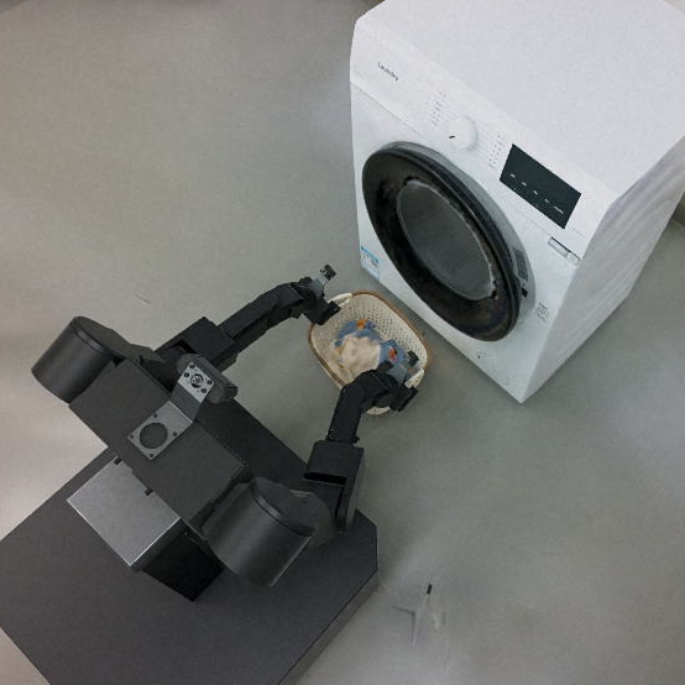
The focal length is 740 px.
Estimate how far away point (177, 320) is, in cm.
201.0
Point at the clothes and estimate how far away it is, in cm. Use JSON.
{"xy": [357, 339], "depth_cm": 189.2}
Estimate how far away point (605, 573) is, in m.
1.776
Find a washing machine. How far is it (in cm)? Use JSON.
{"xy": [526, 98], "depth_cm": 131.3}
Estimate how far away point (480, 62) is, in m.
1.347
